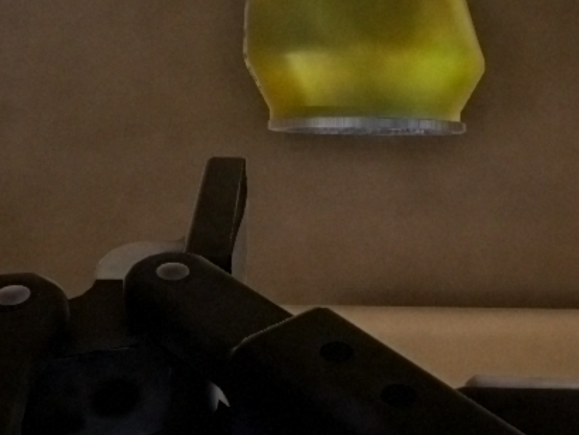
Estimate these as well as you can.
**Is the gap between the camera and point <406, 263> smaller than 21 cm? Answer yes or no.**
No

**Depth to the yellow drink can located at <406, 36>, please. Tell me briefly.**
Approximately 21.9 cm.

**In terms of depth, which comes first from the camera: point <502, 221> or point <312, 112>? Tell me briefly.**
Looks like point <312, 112>.

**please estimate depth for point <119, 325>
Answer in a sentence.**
It's 11.2 cm away.

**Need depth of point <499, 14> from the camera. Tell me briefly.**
Close to 28.0 cm.

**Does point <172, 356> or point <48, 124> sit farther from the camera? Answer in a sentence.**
That would be point <48, 124>.

